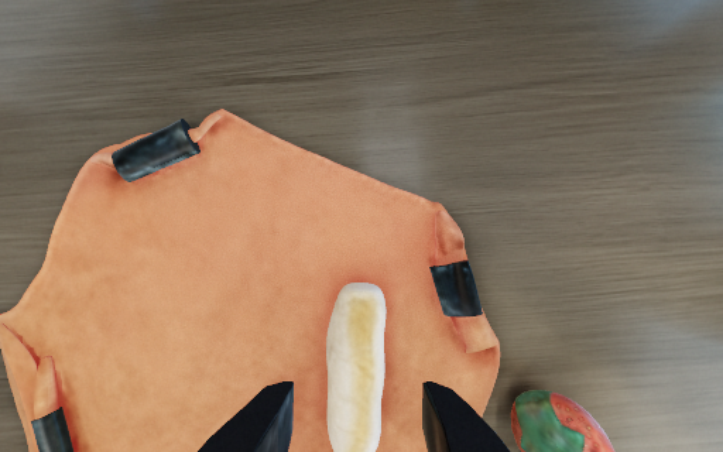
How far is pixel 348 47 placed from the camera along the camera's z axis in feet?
0.489

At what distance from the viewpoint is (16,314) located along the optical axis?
138mm

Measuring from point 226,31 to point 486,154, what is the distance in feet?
0.658

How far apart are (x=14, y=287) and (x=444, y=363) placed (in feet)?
0.943

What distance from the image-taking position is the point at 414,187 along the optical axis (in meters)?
0.143

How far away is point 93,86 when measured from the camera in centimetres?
14.9

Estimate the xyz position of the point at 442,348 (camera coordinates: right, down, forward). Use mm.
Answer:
(51, 77, 135)

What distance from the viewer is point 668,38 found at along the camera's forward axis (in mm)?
147

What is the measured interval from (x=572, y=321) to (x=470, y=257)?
0.250 ft

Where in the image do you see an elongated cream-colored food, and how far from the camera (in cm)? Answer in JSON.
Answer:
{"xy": [356, 393], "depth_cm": 11.2}

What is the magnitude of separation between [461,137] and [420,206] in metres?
0.056

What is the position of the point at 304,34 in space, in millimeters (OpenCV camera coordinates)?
(-40, -135, 150)

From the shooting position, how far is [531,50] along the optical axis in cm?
14.8

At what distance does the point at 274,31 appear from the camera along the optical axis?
150mm

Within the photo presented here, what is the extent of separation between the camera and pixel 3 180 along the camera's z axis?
146mm
